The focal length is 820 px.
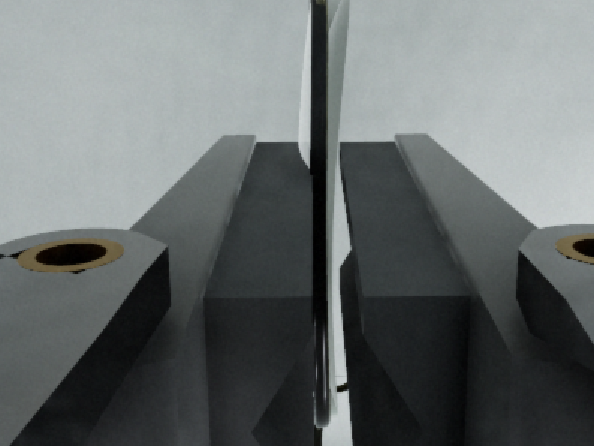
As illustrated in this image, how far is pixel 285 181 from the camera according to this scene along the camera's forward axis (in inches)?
3.50

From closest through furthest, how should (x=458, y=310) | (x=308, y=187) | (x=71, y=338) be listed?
(x=71, y=338), (x=458, y=310), (x=308, y=187)

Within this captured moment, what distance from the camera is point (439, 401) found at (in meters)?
0.059

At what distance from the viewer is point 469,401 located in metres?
0.058

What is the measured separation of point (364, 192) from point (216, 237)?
0.072 feet

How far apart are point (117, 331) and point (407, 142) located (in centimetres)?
7.0

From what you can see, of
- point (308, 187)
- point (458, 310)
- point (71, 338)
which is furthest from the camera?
point (308, 187)

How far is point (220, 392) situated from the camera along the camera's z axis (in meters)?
0.060

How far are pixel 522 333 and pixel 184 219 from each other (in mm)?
35

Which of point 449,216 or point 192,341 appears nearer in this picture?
point 192,341

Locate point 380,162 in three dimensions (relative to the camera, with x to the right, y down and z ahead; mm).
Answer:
(10, -7, 98)

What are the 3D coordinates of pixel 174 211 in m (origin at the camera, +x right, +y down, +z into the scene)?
(-0.011, -0.001, 0.075)

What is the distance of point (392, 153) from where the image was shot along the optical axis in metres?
0.102

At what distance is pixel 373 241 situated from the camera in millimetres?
69

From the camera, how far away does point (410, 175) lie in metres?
0.091

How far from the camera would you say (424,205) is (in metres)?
0.079

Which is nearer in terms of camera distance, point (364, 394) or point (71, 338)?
point (71, 338)

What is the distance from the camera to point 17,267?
1.84 inches

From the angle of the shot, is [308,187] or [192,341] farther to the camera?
[308,187]

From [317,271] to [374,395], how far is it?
2.3cm

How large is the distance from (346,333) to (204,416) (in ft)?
0.126

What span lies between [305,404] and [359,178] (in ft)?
0.086

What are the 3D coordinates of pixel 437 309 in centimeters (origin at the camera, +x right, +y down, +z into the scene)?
(1.0, 0.6, 5.7)
